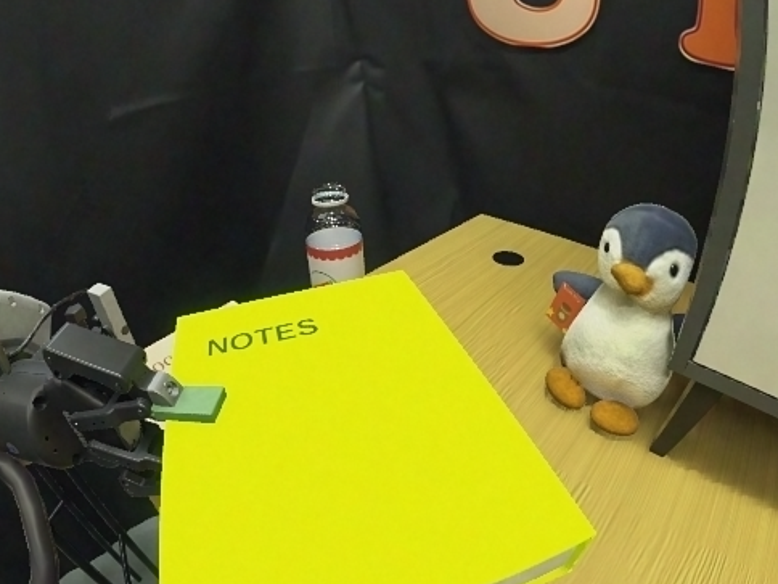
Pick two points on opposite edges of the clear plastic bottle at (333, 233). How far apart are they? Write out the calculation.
Real span ~ 6.2 cm
Opposite edges: (305, 237), (361, 231)
Apparent span = sqrt((361 - 305)**2 + (237 - 231)**2) = 56 px
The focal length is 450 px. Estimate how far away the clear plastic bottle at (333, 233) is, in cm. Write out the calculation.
Distance = focal length * real span / apparent span = 450 * 6.2 / 56 = 49.8 cm
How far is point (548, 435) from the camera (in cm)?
40.9
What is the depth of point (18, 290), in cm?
68.5
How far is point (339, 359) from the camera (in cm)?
25.9
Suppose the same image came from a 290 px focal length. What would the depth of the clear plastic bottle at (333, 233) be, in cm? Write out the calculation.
Distance = focal length * real span / apparent span = 290 * 6.2 / 56 = 32.1 cm
